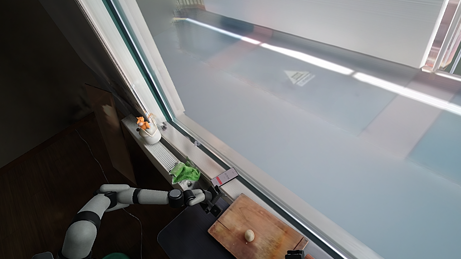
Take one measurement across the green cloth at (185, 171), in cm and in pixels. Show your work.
Physical size ≈ 18.1 cm
Opposite edges: (169, 174), (199, 170)
Size in pixels = √((199 - 169)² + (174 - 170)²) = 30 px
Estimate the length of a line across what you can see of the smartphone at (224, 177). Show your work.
Physical size ≈ 15.3 cm
Opposite edges: (213, 184), (236, 171)
Size in pixels = √((236 - 213)² + (184 - 171)²) = 26 px
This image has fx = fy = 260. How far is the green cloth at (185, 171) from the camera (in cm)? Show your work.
Distance = focal length · physical size / size in pixels = 260 · 18.1 / 30 = 156.9 cm
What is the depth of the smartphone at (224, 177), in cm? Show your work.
Distance = focal length · physical size / size in pixels = 260 · 15.3 / 26 = 153.0 cm
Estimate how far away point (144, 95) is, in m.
1.74
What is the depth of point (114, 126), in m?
2.15
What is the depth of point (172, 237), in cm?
129.8
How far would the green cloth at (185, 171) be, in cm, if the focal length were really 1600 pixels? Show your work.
Distance = focal length · physical size / size in pixels = 1600 · 18.1 / 30 = 965.3 cm
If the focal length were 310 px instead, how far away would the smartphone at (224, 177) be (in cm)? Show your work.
Distance = focal length · physical size / size in pixels = 310 · 15.3 / 26 = 182.4 cm
